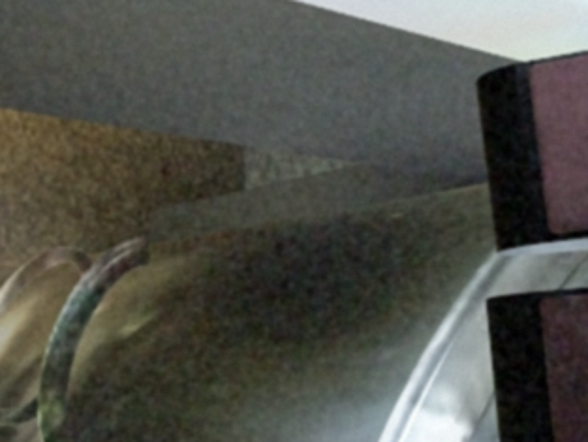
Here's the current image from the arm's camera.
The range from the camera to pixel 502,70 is 0.140 meters.
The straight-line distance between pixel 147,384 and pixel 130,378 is 0.015 meters.
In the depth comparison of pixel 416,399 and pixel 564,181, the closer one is pixel 564,181.
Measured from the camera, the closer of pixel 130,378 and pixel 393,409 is pixel 393,409.
